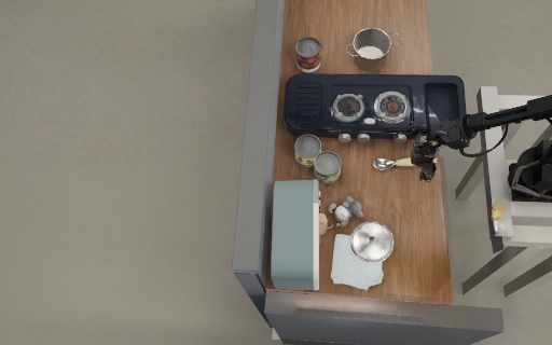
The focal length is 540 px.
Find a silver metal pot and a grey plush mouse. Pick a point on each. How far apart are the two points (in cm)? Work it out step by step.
Silver metal pot: at (371, 52), depth ≈ 143.6 cm
Grey plush mouse: at (354, 206), depth ≈ 124.5 cm
Gap across the image ≈ 40.2 cm
Depth gap = 143.6 - 124.5 = 19.1 cm
Distance = √(gap across the image² + depth gap²) = √(40.2² + 19.1²) = 44.5 cm
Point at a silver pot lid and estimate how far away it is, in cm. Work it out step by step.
Pixel: (367, 242)
Edges: (350, 242), (394, 242)
Apparent size = 394 - 350 = 44 px
True size ≈ 9.8 cm
Depth = focal length × true size / apparent size = 540 × 9.8 / 44 = 120.3 cm
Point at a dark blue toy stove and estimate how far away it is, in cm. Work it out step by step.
Pixel: (370, 104)
Edges: (284, 107), (465, 109)
Apparent size = √((465 - 284)² + (109 - 107)²) = 181 px
True size ≈ 43.4 cm
Depth = focal length × true size / apparent size = 540 × 43.4 / 181 = 129.5 cm
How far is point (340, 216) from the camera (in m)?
1.24
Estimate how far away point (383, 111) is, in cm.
131.4
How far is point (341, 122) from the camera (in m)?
1.32
